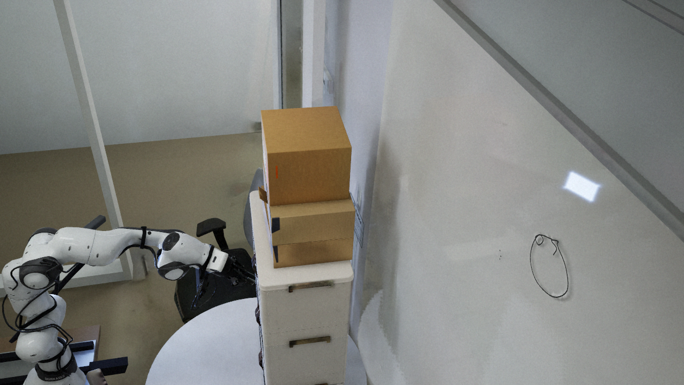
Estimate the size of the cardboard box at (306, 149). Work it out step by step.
True size ≈ 30.0 cm
Opposite edges: (304, 107), (310, 202)
Apparent size = √((310 - 304)² + (202 - 107)²) = 95 px
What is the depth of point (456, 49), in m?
1.274
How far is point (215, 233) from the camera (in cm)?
332.5
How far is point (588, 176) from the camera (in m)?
0.880
